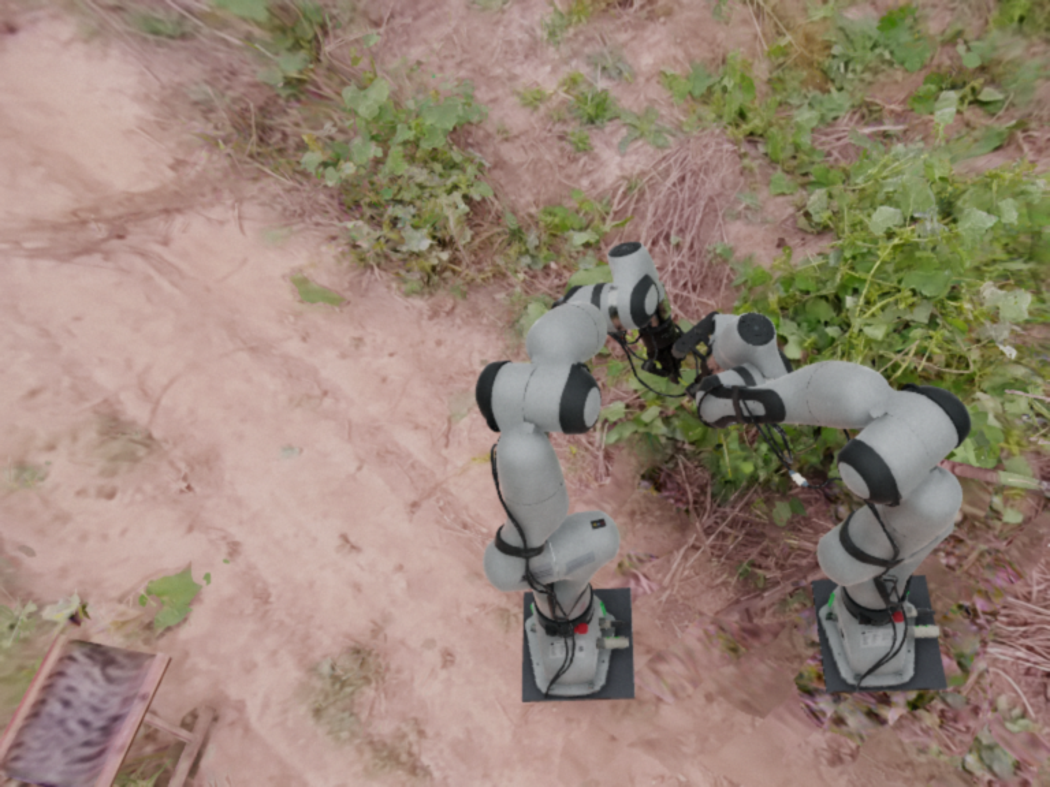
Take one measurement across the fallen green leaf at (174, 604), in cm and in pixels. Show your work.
Physical size ≈ 11.5 cm
Edge pixels: (160, 578), (183, 619)
Apparent size = sqrt((183 - 160)^2 + (619 - 578)^2) = 47 px
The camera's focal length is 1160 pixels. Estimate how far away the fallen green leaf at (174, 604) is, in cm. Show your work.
Depth = focal length * physical size / apparent size = 1160 * 11.5 / 47 = 283.8 cm
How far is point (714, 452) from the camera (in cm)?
272.3
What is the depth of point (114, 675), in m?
2.32
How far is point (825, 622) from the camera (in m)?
2.32
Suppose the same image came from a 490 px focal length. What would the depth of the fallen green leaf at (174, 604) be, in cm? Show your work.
Depth = focal length * physical size / apparent size = 490 * 11.5 / 47 = 119.9 cm
